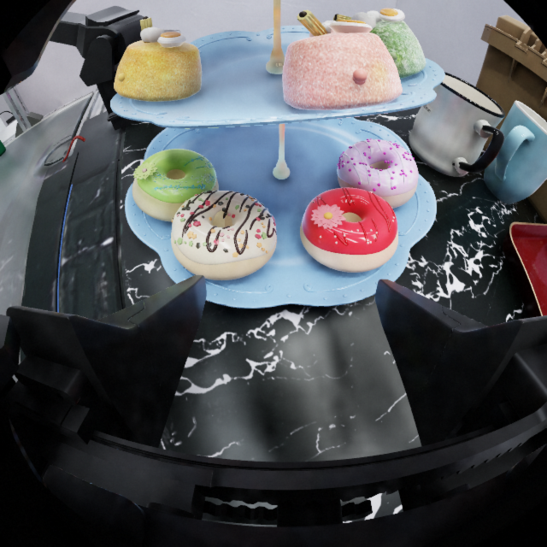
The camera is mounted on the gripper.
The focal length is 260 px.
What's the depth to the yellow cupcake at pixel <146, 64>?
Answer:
0.092 m
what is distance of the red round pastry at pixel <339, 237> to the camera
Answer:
0.145 m
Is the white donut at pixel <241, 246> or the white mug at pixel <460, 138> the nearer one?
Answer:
The white donut
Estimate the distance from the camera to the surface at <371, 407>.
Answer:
0.137 m
